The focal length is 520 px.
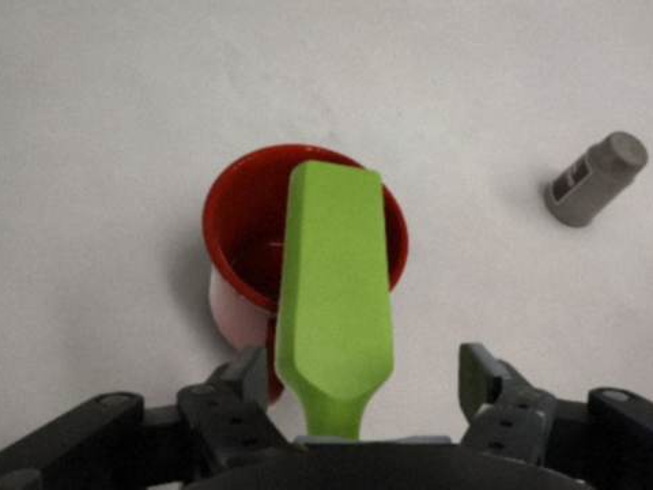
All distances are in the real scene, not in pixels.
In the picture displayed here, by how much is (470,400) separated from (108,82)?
1.019 feet

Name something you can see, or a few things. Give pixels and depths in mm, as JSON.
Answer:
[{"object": "toy pepper shaker", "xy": [589, 193], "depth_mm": 353}]

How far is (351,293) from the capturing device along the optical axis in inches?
7.39

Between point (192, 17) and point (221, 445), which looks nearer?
point (221, 445)

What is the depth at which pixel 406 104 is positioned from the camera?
407mm

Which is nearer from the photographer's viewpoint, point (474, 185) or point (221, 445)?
point (221, 445)

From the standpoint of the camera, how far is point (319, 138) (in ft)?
1.204

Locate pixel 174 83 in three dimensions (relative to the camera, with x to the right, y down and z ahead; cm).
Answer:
(-10.3, -11.0, 36.1)

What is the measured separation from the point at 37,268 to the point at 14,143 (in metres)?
0.084

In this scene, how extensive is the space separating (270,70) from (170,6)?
90mm

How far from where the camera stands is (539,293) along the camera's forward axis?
0.343 meters

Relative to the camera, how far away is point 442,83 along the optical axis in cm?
43.0

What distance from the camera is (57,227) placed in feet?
0.954

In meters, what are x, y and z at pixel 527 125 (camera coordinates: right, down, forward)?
(0.171, -0.101, 0.429)

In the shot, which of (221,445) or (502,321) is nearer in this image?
(221,445)

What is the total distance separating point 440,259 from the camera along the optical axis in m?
0.339

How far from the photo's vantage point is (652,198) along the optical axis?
0.422 m

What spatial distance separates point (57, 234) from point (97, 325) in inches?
2.28
